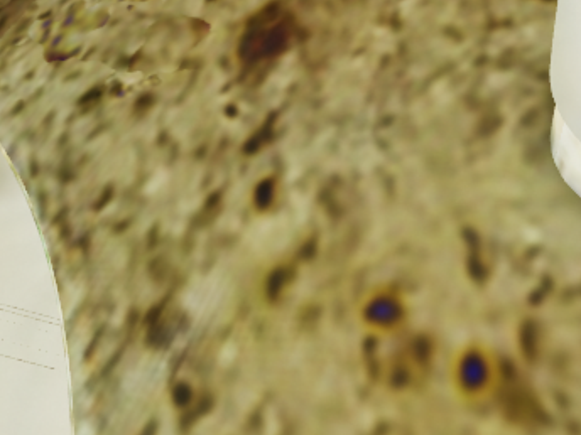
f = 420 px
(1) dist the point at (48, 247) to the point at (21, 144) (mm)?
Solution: 39 millimeters
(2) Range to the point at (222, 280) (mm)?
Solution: 102 millimeters
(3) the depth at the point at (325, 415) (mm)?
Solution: 82 millimeters
